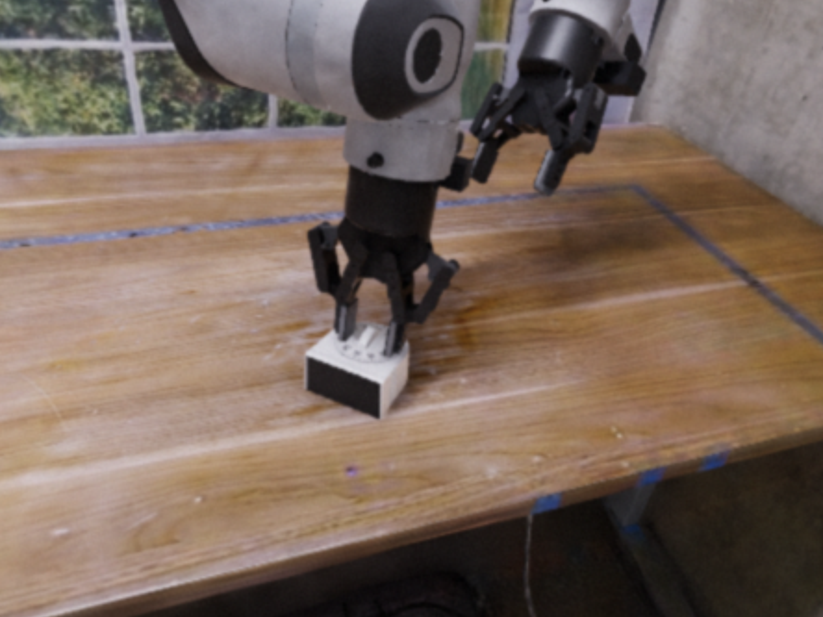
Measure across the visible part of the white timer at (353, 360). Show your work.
Actual size ≈ 9.3 cm
Edge pixels: (313, 344), (405, 382)
Apparent size = √((405 - 313)² + (382 - 344)²) = 100 px
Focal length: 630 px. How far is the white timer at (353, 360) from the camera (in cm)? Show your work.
Depth = focal length · actual size / apparent size = 630 · 9.3 / 100 = 58.6 cm
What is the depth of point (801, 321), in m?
0.75
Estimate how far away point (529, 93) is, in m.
0.62
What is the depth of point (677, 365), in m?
0.66
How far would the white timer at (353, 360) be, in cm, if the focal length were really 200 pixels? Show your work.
Depth = focal length · actual size / apparent size = 200 · 9.3 / 100 = 18.6 cm
